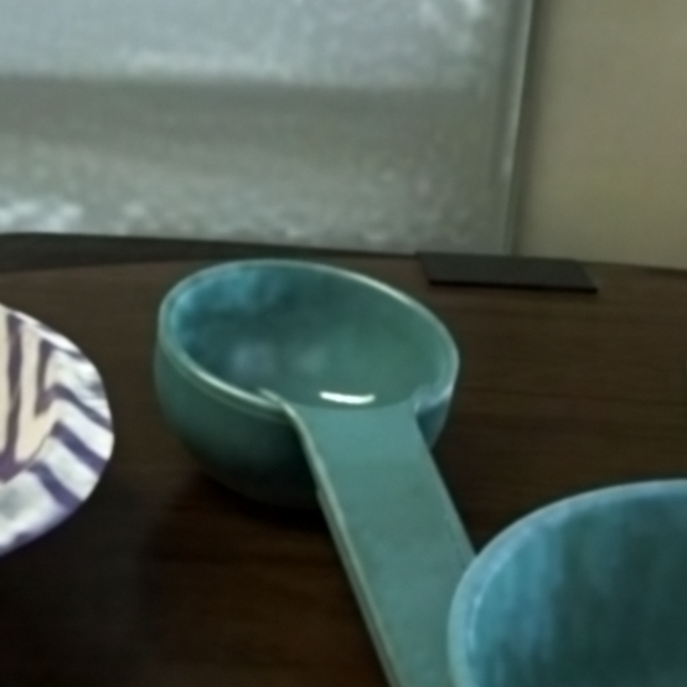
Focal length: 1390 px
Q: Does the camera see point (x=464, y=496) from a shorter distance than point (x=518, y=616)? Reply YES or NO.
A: NO
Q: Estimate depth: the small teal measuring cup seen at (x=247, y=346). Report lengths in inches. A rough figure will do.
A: 12
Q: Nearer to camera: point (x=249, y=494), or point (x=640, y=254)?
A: point (x=249, y=494)
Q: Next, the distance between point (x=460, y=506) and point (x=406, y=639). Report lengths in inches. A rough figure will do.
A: 3
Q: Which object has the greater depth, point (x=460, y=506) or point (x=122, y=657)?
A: point (x=460, y=506)
